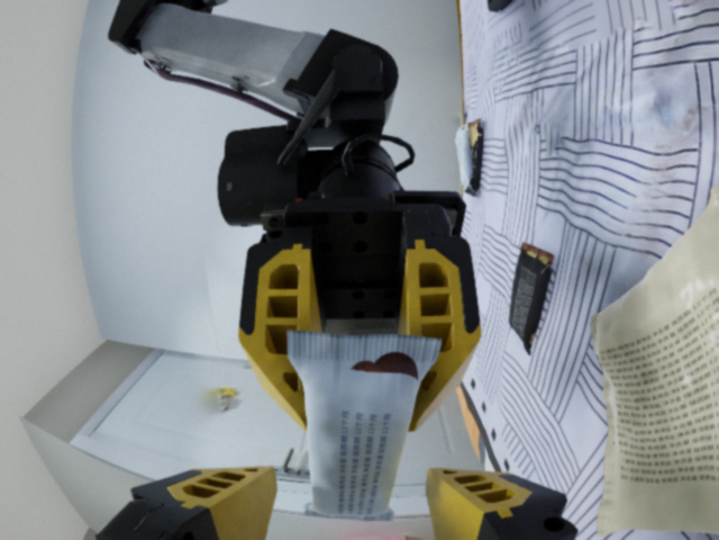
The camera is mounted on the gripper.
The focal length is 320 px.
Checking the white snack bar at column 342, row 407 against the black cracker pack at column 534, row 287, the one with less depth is the white snack bar.
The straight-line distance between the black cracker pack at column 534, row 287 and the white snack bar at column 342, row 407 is 267 mm.
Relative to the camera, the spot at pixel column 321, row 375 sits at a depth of 84 mm.
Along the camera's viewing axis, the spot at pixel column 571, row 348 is 230 mm out.
